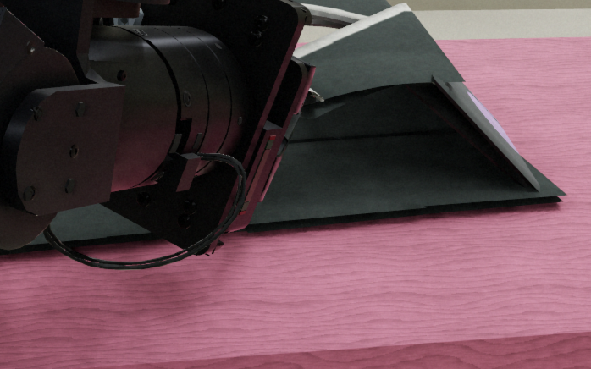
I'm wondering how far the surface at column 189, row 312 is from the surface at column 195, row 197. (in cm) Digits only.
5.0
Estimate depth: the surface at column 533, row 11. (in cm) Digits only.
137.9
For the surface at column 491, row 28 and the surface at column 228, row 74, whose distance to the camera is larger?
surface at column 491, row 28
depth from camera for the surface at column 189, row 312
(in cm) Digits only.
59.5
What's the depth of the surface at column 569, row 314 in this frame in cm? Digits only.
61.3
